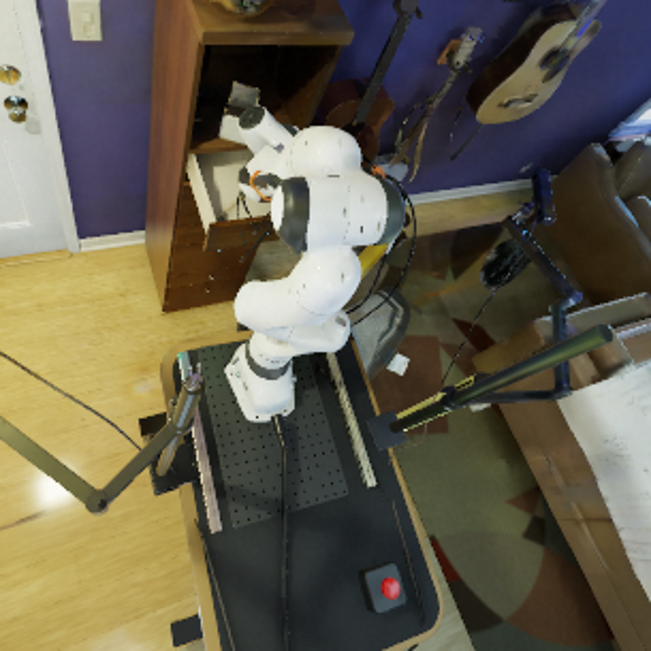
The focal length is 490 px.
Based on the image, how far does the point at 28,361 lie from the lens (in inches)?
76.40

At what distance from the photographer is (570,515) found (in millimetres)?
2239

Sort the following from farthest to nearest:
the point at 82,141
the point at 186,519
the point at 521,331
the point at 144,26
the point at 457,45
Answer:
1. the point at 521,331
2. the point at 457,45
3. the point at 82,141
4. the point at 144,26
5. the point at 186,519

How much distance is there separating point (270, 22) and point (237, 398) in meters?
0.902

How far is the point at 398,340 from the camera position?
2.524 m

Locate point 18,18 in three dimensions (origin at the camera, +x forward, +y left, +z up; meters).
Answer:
(1.144, 0.806, 0.807)

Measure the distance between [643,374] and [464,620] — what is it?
1216mm

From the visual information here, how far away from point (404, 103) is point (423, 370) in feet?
4.234

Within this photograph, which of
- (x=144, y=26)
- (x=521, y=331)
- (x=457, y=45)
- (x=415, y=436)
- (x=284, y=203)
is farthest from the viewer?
(x=415, y=436)

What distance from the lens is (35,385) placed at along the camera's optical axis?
1.919 metres

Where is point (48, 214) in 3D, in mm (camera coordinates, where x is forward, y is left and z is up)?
(1887, 1152, 461)

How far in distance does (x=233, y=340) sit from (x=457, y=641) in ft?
5.430

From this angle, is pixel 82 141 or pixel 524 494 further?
pixel 524 494

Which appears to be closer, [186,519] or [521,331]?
[186,519]

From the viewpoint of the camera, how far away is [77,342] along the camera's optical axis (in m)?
2.037

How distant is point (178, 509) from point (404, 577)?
1034 millimetres

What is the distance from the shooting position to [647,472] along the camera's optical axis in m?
1.858

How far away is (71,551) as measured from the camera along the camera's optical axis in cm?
177.2

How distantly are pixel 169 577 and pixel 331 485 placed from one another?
3.233ft

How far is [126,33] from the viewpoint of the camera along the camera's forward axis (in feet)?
4.272

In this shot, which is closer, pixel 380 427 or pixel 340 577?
pixel 340 577

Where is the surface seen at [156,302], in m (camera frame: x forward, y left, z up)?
(2.228, 0.799, 0.114)

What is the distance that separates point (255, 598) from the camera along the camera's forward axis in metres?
1.139
